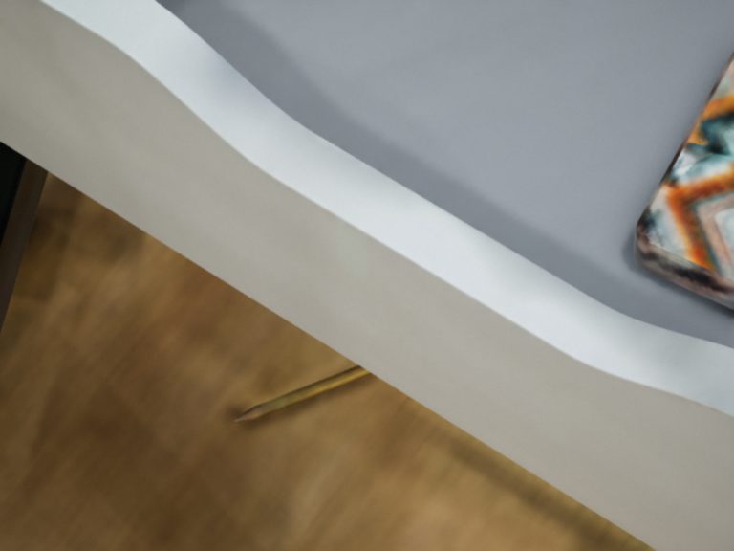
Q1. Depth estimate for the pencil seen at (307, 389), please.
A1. 1303 millimetres

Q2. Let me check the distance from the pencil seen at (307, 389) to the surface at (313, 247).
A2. 696 millimetres

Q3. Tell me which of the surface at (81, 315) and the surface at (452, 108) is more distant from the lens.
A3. The surface at (81, 315)

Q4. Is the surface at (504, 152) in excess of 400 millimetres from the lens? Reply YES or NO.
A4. YES

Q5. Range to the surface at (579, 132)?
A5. 676 millimetres

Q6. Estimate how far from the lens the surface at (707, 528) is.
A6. 597 millimetres

